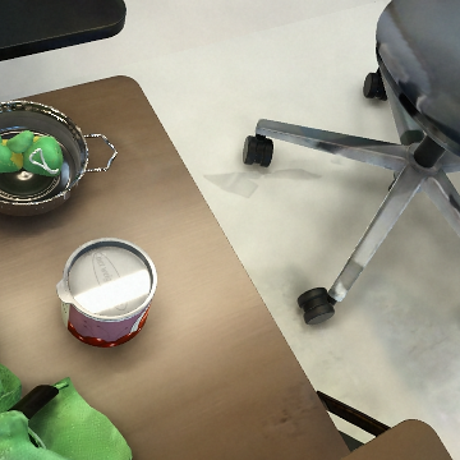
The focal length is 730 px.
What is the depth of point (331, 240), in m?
1.521
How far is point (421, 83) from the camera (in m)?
1.075
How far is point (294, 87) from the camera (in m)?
1.703
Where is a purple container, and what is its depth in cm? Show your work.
Pixel: (106, 329)
Opposite edges: (65, 325), (145, 322)
Span in the image = sqrt((145 - 65)^2 + (325 - 322)^2) = 80 px
True span ≈ 5.8 cm
Depth = focal length * true span / span in the image = 730 * 5.8 / 80 = 52.9 cm
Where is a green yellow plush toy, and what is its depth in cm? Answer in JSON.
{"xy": [47, 153], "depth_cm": 56.8}
